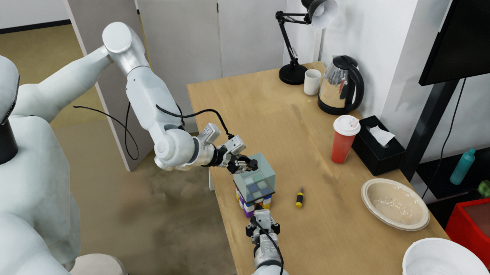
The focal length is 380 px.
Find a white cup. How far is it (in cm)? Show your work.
Position in the image: (312, 82)
Edge pixels: (309, 95), (313, 69)
Size in pixels = √((313 − 309)² + (95 − 69)²) = 26 px
Actual size ≈ 11.4 cm
Depth = focal length × actual size / size in pixels = 380 × 11.4 / 26 = 166.6 cm
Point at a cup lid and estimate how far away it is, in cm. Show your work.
Position in the image: (338, 126)
Edge pixels: (333, 125), (360, 125)
Size in pixels = 360 − 333 = 27 px
Actual size ≈ 9.1 cm
Depth = focal length × actual size / size in pixels = 380 × 9.1 / 27 = 128.1 cm
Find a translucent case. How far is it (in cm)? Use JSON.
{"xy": [265, 175], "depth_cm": 115.7}
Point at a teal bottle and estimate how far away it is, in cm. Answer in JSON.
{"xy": [464, 163], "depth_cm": 149.9}
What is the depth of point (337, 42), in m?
1.72
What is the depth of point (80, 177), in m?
2.35
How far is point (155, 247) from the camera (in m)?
2.01
